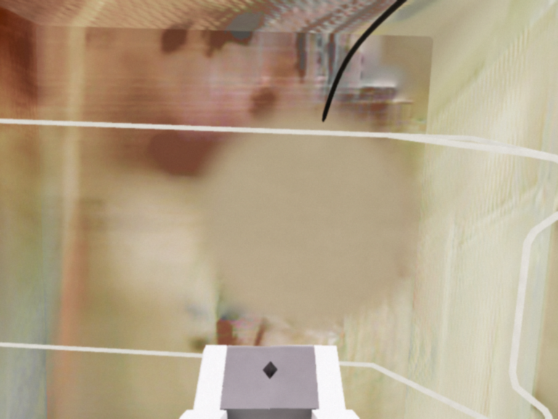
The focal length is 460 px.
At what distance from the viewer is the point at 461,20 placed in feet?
1.810

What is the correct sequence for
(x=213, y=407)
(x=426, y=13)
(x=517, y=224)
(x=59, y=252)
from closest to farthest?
(x=213, y=407), (x=517, y=224), (x=426, y=13), (x=59, y=252)

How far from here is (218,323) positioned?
73.8 centimetres

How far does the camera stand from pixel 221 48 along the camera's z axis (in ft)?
2.242

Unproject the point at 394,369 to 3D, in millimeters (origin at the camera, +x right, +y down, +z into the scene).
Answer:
(184, 256, 736)

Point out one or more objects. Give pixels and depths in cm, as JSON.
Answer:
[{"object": "black cord", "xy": [326, 109], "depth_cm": 68.3}]

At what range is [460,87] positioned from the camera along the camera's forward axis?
54.7 centimetres

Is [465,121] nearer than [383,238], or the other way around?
[465,121]

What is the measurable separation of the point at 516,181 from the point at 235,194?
1.360 ft

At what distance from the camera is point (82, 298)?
743 mm

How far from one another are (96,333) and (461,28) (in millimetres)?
693

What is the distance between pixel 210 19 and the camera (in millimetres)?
622

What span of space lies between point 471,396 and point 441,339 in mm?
106

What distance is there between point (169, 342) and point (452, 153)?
51.5 centimetres

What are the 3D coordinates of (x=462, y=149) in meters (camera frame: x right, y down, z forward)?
(0.212, -0.069, 0.531)

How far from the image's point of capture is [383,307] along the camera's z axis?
72.3 centimetres

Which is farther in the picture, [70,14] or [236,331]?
[236,331]

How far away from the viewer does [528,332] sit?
36.6cm
